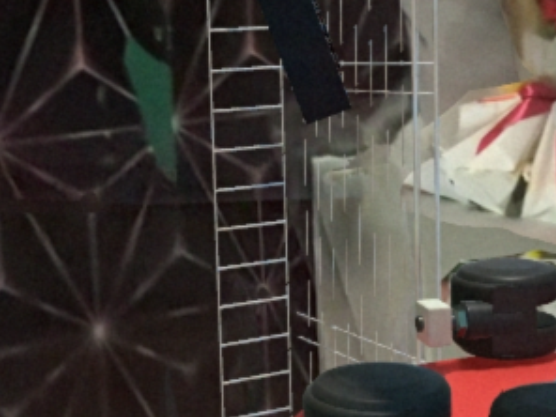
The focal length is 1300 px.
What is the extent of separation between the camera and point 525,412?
421mm

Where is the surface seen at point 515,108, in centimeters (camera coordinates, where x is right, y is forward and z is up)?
(30.6, 168.9, 13.0)

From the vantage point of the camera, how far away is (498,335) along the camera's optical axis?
0.612 m

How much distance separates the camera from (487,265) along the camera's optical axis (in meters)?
0.631

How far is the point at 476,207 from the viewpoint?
1.615 meters

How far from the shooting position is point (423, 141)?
5.557 ft

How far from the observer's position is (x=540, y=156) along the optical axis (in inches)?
64.79

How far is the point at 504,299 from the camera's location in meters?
0.610

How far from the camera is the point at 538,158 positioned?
5.395ft

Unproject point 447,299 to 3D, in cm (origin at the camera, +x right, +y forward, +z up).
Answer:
(21.0, 162.1, -11.3)
